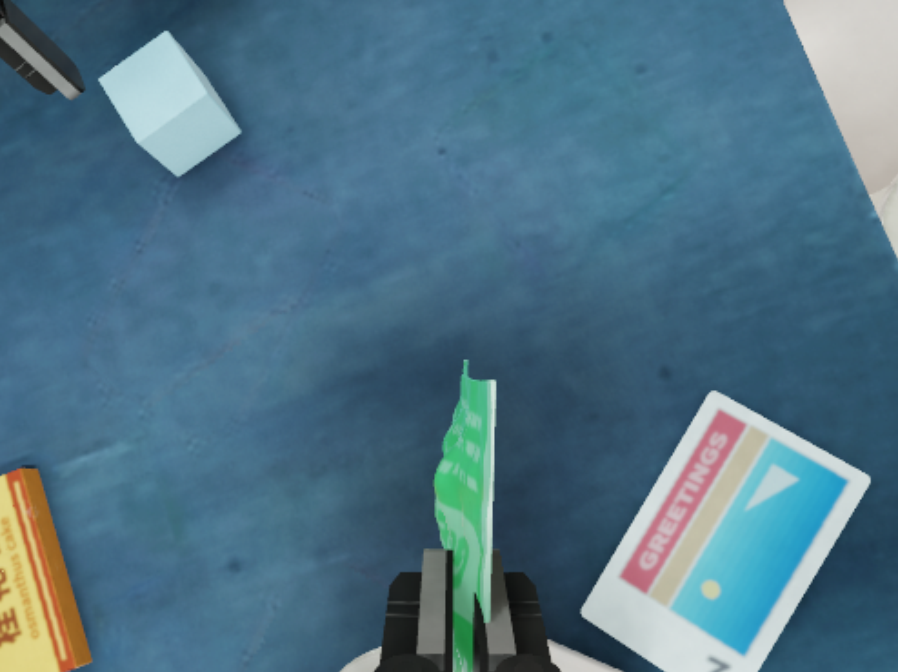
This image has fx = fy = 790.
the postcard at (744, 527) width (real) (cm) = 9
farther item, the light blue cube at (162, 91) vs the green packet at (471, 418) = light blue cube
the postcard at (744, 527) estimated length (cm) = 14
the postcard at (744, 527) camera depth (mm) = 418
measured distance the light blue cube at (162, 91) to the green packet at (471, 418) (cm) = 37
